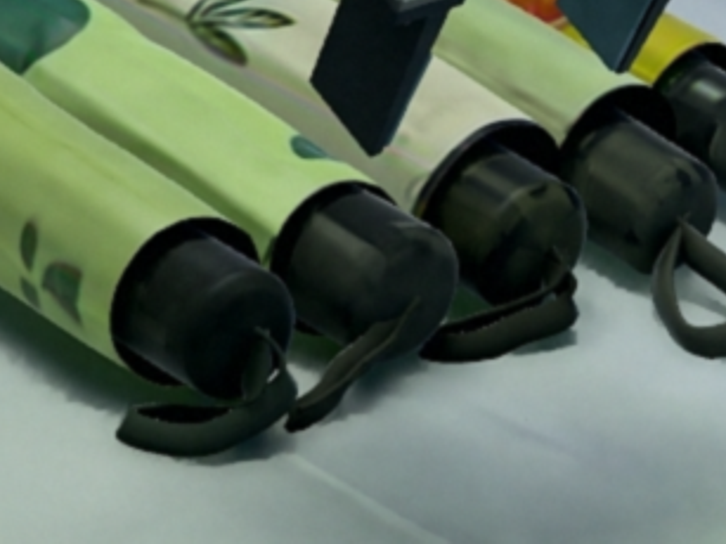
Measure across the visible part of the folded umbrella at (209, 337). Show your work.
True span ~ 5.0 cm
Endpoints: (123, 343), (293, 333)
Apparent span = sqrt((293 - 123)**2 + (343 - 333)**2) = 170 px
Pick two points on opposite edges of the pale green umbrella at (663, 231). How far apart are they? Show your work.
True span ~ 3.9 cm
Endpoints: (624, 264), (717, 186)
Apparent span = sqrt((717 - 624)**2 + (264 - 186)**2) = 121 px
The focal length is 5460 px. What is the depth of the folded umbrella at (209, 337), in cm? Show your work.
Distance = focal length * true span / apparent span = 5460 * 5.0 / 170 = 160.6 cm
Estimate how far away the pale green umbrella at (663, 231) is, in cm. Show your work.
Distance = focal length * true span / apparent span = 5460 * 3.9 / 121 = 176.0 cm
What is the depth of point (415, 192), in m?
1.641
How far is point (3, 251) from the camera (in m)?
1.596
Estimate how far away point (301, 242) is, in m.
1.605
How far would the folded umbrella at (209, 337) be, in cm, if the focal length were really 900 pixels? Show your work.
Distance = focal length * true span / apparent span = 900 * 5.0 / 170 = 26.5 cm
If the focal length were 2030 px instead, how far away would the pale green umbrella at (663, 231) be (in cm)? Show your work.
Distance = focal length * true span / apparent span = 2030 * 3.9 / 121 = 65.4 cm
